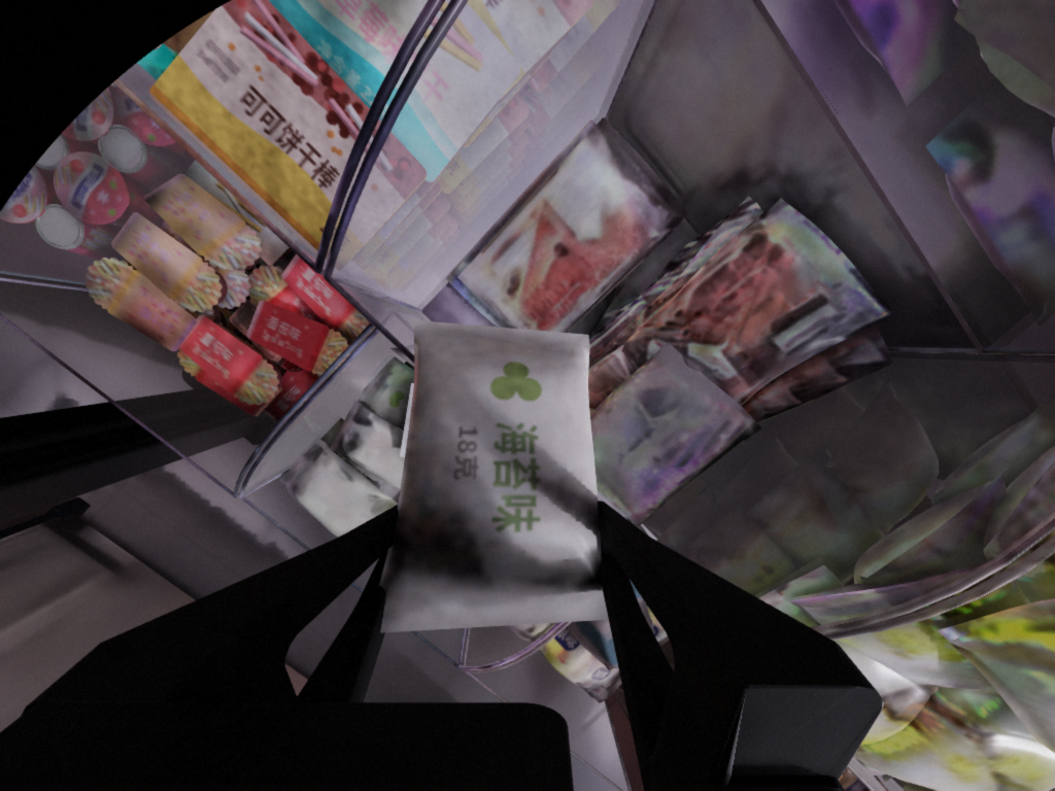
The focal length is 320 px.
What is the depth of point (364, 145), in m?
0.116
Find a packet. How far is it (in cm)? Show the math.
Pixel: (637, 466)
Opposite edges: (616, 387), (696, 477)
Apparent size = sqrt((696 - 616)^2 + (477 - 387)^2) = 120 px
True size ≈ 10.1 cm
Depth = focal length * true size / apparent size = 320 * 10.1 / 120 = 26.9 cm
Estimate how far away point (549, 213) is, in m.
0.271
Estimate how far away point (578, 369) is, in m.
0.135
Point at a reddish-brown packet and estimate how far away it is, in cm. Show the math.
Pixel: (750, 296)
Opposite edges: (700, 267), (788, 369)
Apparent size = sqrt((788 - 700)^2 + (369 - 267)^2) = 135 px
True size ≈ 10.1 cm
Depth = focal length * true size / apparent size = 320 * 10.1 / 135 = 23.9 cm
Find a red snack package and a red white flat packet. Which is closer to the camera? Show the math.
Red snack package: at (239, 356), depth ≈ 36.6 cm
Red white flat packet: at (633, 217), depth ≈ 27.2 cm
Depths: 27.2 < 36.6
Closer to the camera: red white flat packet
